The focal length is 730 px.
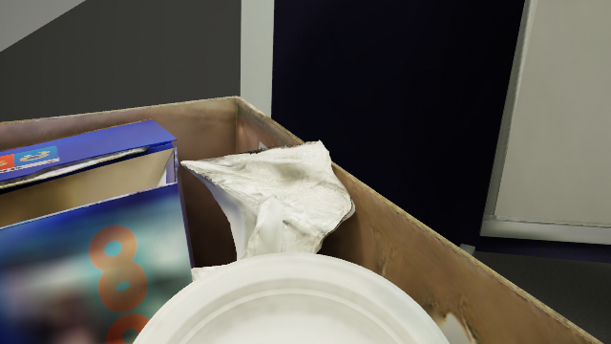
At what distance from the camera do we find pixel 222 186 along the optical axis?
17.44 inches

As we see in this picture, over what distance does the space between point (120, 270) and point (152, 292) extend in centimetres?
2.2

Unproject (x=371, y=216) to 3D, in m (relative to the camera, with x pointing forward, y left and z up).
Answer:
(0.432, -0.039, -0.026)

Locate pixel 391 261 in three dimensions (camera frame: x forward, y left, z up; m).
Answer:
(0.419, -0.050, -0.052)

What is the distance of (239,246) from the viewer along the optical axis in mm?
461

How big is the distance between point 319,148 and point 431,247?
0.409ft

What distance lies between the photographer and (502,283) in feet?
1.113

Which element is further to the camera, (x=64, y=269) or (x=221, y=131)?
(x=221, y=131)

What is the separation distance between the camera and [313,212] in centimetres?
43.9

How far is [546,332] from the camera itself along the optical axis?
318mm

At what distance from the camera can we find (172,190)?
40.1cm

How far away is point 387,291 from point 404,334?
23 mm

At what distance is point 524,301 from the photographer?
328mm

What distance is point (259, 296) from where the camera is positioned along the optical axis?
37.2cm

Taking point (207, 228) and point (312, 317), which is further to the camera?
point (207, 228)

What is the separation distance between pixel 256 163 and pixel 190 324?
5.83 inches

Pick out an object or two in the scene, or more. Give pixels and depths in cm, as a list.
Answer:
- crumpled white material (263,207): 42.2 cm

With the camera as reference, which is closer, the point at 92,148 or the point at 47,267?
the point at 47,267
